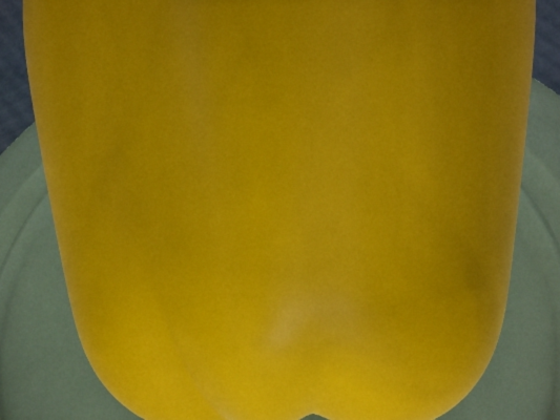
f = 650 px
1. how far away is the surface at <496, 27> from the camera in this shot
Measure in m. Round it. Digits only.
0.08
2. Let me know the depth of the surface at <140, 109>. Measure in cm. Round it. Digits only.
8
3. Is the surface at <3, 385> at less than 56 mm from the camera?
No
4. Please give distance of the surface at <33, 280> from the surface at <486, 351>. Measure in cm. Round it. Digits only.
10
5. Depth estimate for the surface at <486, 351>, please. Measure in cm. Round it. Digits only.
8
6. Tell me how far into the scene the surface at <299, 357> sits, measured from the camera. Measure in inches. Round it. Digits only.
3
